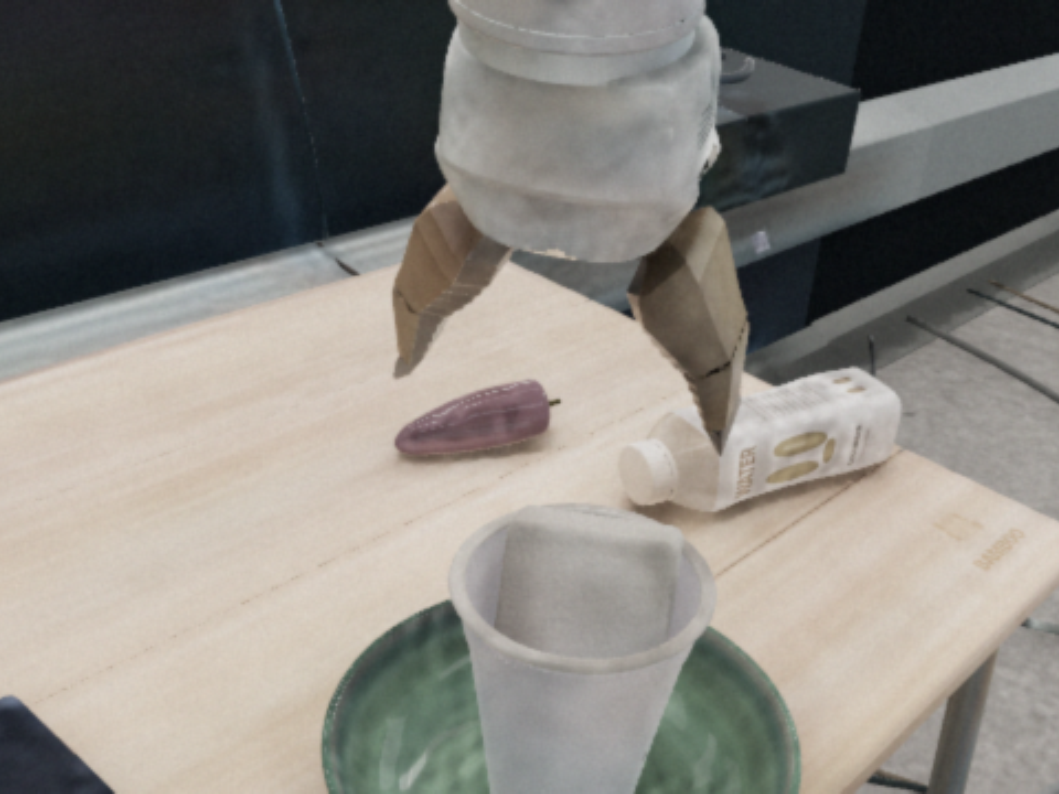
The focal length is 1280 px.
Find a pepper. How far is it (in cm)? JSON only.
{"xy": [488, 413], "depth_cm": 82.4}
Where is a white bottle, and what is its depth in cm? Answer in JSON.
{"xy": [837, 431], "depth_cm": 83.5}
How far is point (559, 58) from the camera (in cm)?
38.3
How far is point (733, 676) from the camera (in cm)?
60.7
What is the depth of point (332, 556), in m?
0.72
